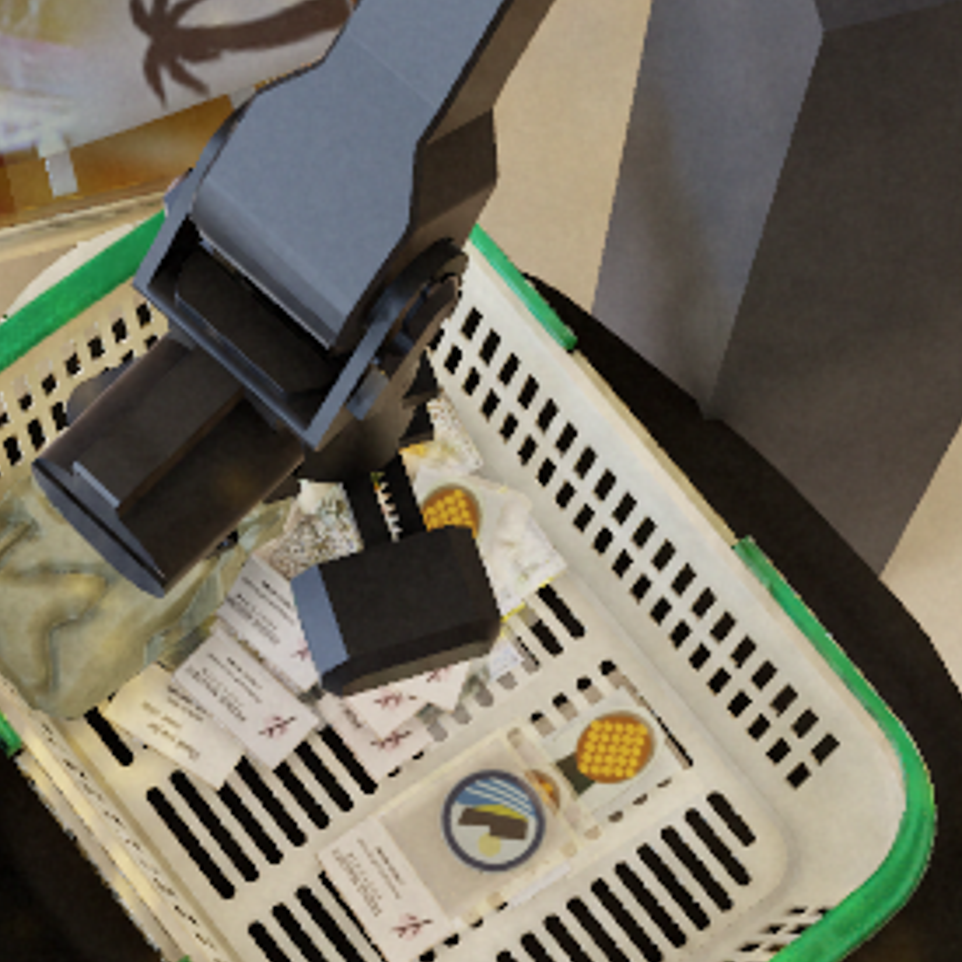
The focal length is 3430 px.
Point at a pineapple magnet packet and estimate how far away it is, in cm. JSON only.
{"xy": [606, 781], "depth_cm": 149.9}
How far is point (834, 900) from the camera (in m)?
1.411
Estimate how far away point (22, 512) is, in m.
1.517
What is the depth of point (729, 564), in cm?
141.5
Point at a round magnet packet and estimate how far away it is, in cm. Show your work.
Position in the image: (425, 841)
Edge pixels: (353, 912), (542, 787)
Apparent span = sqrt((542 - 353)**2 + (912 - 787)**2) = 227 px
True span ~ 9.9 cm
Distance from the camera = focal length * true span / apparent span = 3430 * 9.9 / 227 = 149.6 cm
